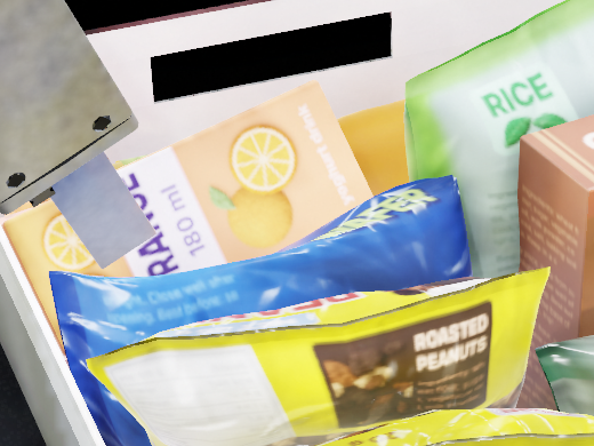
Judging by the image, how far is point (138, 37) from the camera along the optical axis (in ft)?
2.666

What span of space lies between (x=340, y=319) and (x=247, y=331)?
0.091ft

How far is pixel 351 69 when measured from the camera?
84.7 centimetres

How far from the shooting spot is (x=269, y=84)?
0.838m

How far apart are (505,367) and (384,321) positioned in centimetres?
4.1

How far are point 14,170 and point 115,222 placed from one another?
0.332 feet

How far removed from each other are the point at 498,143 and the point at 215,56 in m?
0.331

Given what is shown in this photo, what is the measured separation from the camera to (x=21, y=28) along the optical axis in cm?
55.6

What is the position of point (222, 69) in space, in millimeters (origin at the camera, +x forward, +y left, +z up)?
(976, 32, 65)

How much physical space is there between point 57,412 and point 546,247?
0.155 m

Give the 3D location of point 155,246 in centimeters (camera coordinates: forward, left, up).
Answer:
(75.2, 4.6, -0.8)

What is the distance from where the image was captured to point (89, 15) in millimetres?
1020

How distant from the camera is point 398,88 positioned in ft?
2.813

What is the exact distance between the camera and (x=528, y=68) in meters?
0.675

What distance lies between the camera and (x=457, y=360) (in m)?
0.624

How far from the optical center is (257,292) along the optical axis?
26.18 inches

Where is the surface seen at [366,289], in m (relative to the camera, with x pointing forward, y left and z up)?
(0.669, -0.020, -0.019)
